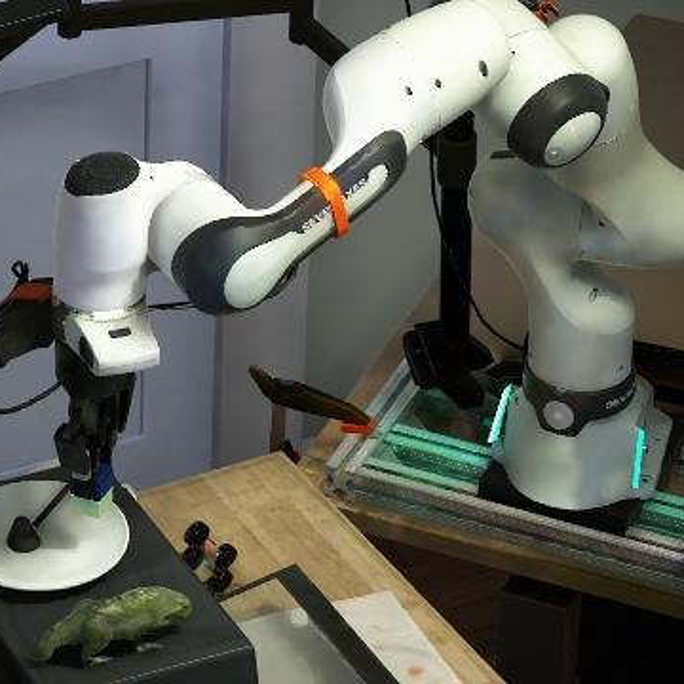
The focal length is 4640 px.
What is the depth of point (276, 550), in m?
4.896
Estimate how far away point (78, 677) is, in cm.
436.3
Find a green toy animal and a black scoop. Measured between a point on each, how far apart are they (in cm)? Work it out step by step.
Green toy animal: at (143, 620), depth ≈ 437.9 cm
Black scoop: at (27, 536), depth ≈ 451.3 cm
Gap across the image ≈ 13.5 cm
Depth gap = 451.3 − 437.9 = 13.4 cm
Distance = √(gap across the image² + depth gap²) = √(13.5² + 13.4²) = 19.0 cm
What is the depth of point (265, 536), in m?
4.916
